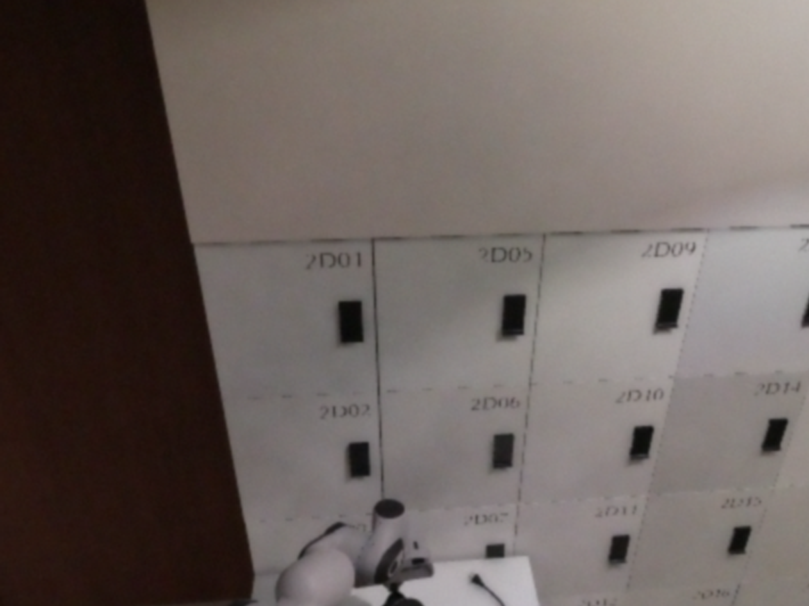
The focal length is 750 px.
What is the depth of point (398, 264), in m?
1.667
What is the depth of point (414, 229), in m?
1.609
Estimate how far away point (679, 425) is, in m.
2.024
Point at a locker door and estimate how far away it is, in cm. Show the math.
Pixel: (635, 311)
Opposite edges: (536, 305), (690, 305)
Span in pixels = 690 − 536 = 154 px
Real span ≈ 38.2 cm
Depth = focal length × real span ÷ span in pixels = 750 × 38.2 ÷ 154 = 186.0 cm
